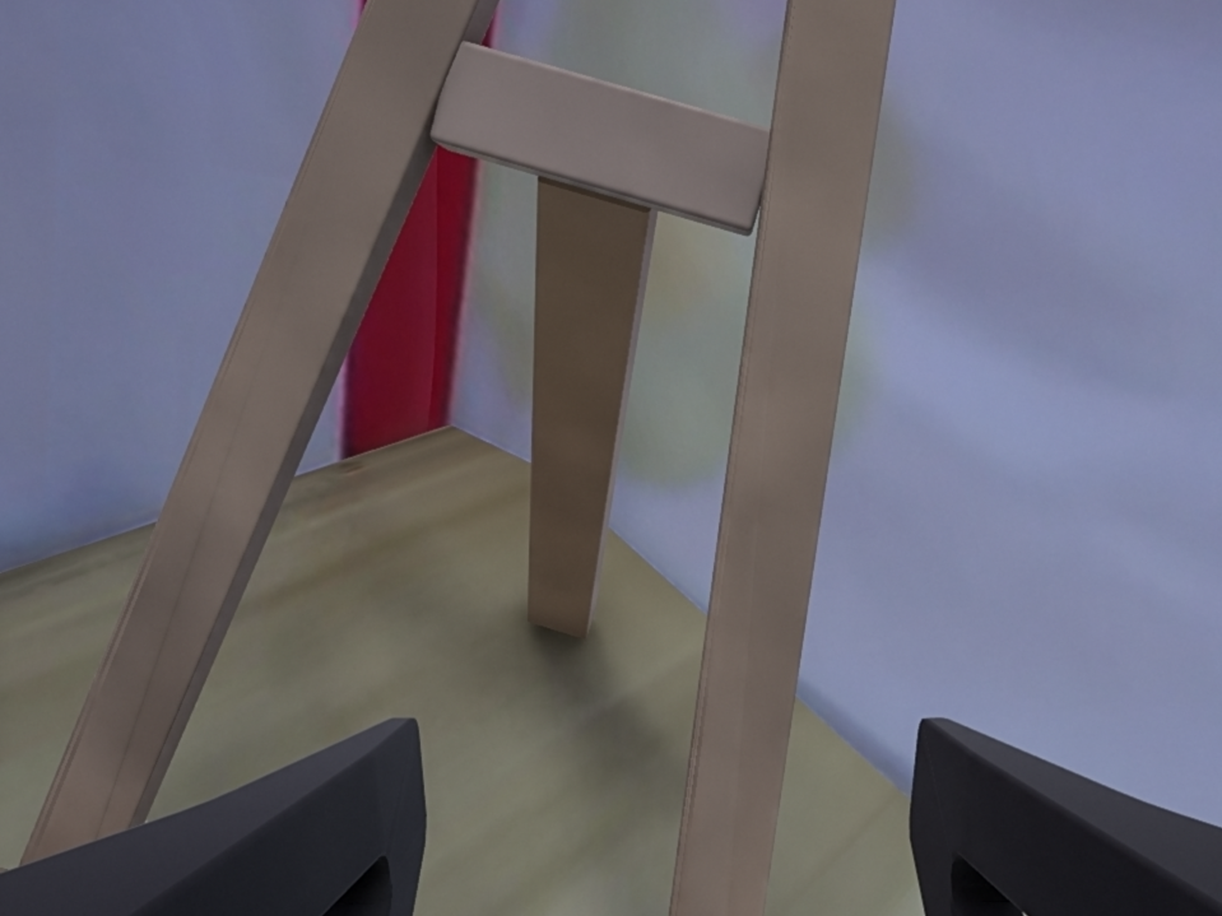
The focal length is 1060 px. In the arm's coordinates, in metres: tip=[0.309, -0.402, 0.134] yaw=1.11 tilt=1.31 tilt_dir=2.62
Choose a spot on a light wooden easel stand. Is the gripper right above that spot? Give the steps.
Light wooden easel stand: at (523, 122)
Where the gripper would land: below the image
Offset right in the image ≈ -0.031 m
Offset up in the image ≈ 0.120 m
Image right, in the arm's axes = (cos(yaw), sin(yaw)) = (cos(1.11), sin(1.11)) = (0.445, 0.896)
Image up, in the arm's axes = (-sin(yaw), cos(yaw)) = (-0.896, 0.445)
Move = offset right × image right + offset up × image up = -0.031 × (0.445, 0.896) + 0.120 × (-0.896, 0.445) = (-0.121, 0.026) m
Target = tip + move = (0.309, -0.402) + (-0.121, 0.026) = (0.188, -0.376) m
Distance to move = √((-0.121)² + 0.026²) = 0.124 m
Lined up (within 0.02 m)? 0.124 ≥ 0.02, so no
